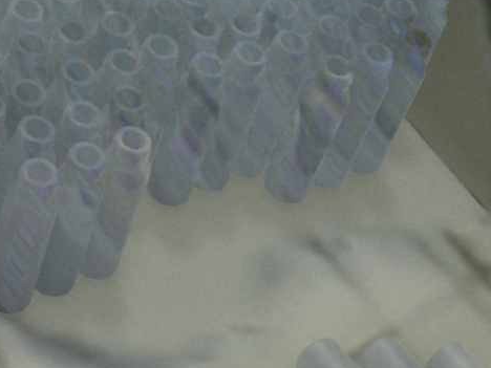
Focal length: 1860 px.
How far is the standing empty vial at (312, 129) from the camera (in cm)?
63.2
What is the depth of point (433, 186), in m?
0.66
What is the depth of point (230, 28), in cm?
59.6
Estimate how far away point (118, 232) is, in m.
0.58
